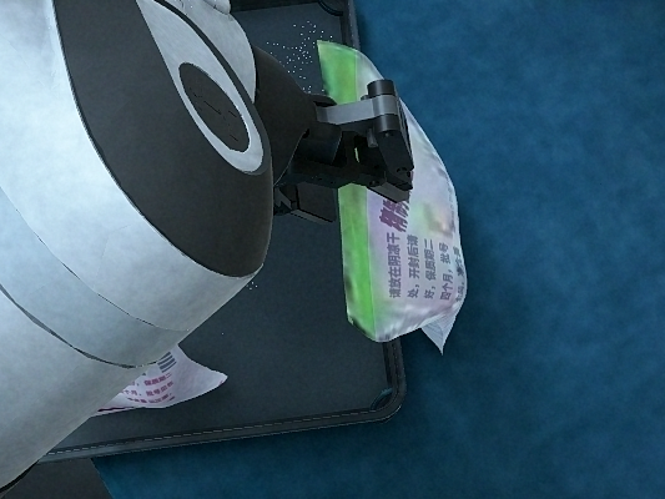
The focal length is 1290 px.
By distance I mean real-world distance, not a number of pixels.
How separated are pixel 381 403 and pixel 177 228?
0.419 meters

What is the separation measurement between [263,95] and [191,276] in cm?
16.9

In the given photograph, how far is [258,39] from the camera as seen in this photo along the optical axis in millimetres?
831

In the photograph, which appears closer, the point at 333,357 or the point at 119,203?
the point at 119,203

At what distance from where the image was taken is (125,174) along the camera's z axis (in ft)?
1.168

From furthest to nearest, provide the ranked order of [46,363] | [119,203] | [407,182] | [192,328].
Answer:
[407,182] → [192,328] → [46,363] → [119,203]

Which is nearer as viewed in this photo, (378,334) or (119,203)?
(119,203)

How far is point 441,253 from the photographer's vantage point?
27.95 inches

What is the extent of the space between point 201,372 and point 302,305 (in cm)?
7.9

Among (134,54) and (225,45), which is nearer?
(134,54)

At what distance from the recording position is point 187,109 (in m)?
0.373

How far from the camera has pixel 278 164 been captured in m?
0.543

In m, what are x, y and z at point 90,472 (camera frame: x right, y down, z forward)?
(-0.253, 0.233, 1.359)

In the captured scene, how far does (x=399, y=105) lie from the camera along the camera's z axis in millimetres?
586

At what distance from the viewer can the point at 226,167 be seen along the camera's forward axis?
0.375m

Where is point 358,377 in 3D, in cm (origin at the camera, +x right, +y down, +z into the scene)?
(1.6, 7.6, 76.8)

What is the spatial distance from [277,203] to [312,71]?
221 millimetres

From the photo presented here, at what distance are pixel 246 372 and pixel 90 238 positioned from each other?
418mm

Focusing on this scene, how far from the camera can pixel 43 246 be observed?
36.1 centimetres

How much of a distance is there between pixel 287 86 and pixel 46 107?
0.196 meters

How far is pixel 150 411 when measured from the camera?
0.764 metres

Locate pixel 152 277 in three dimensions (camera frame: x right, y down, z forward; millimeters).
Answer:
(-51, 8, 367)

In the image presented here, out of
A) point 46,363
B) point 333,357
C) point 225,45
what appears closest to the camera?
point 46,363
